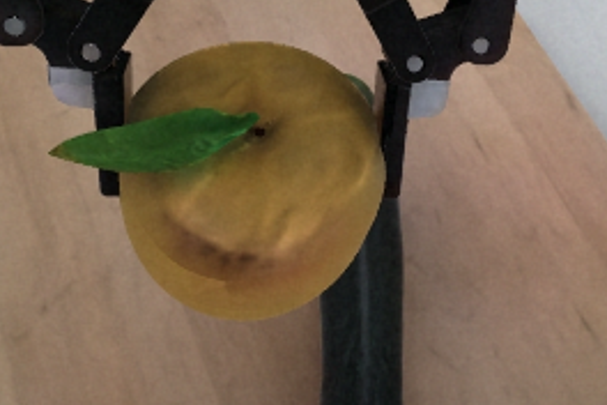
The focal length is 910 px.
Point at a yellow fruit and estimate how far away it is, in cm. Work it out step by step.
Position in the image: (221, 162)
Edges: (140, 259), (354, 82)
Size in the image = √((354 - 140)² + (259 - 82)²) = 278 px
True size ≈ 7.7 cm
Depth = focal length × true size / size in the image = 910 × 7.7 / 278 = 25.2 cm
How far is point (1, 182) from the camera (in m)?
0.422
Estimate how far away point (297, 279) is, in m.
0.247
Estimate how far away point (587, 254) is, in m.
0.450
